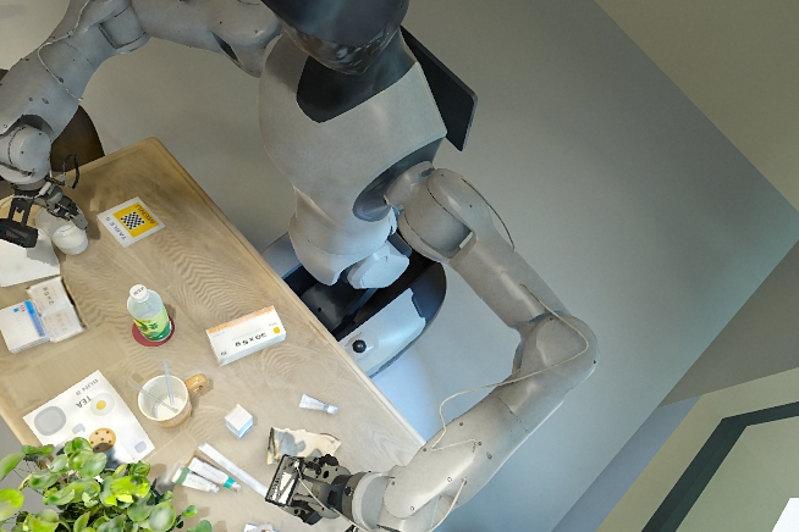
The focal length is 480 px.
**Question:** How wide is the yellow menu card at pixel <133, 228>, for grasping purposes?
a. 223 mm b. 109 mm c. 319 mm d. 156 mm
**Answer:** b

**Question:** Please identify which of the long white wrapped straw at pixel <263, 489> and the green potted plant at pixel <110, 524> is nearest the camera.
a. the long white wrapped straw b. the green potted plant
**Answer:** b

